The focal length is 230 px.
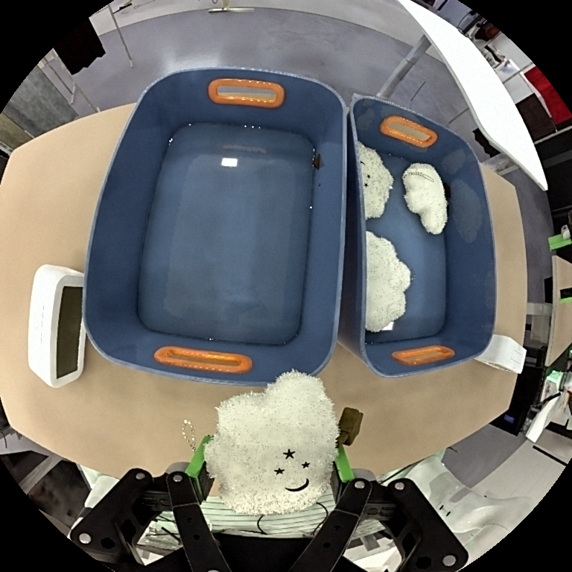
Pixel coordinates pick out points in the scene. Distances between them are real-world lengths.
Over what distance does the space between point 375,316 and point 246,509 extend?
7.77 inches

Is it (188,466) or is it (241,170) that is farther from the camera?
(241,170)

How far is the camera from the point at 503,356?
0.770 feet

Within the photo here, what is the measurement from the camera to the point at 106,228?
147 mm

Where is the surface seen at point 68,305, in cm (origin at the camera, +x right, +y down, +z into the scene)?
(-23.6, 2.1, 17.0)

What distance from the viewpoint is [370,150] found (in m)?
0.225

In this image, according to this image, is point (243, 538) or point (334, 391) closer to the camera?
point (243, 538)

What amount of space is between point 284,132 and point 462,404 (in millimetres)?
531

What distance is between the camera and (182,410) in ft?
0.748

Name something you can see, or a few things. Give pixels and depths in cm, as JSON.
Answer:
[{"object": "white digital clock", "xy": [48, 334], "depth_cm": 14.0}, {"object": "blue basket", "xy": [238, 263], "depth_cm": 23.0}]

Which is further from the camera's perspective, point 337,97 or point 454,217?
point 454,217

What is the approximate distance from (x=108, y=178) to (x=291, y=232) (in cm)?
18.8

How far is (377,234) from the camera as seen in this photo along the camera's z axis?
9.96 inches

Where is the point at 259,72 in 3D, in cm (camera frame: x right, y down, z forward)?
(-2.6, -20.9, 15.5)

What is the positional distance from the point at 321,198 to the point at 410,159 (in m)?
0.188

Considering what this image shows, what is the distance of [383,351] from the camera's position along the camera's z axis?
226mm

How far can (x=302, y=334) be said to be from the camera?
0.746 feet

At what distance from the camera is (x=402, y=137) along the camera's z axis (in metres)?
0.223
